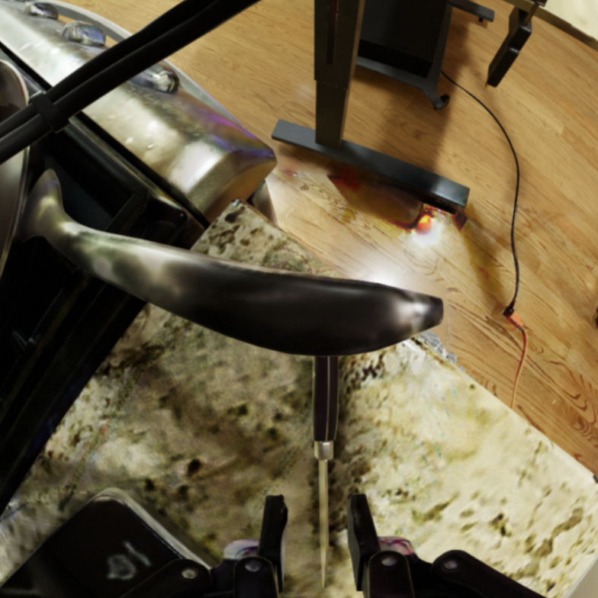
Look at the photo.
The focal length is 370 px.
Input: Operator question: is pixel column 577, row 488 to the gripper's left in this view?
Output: No
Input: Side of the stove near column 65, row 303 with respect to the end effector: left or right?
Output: Left
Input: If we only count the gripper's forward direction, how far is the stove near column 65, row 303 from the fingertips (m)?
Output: 0.072 m
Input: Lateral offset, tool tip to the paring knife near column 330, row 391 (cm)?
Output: Right 1.1 cm
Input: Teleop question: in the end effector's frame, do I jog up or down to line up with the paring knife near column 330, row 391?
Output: Up
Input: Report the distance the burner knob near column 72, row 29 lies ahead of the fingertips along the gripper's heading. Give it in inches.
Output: 5.3 in
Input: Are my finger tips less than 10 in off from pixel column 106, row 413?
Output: Yes
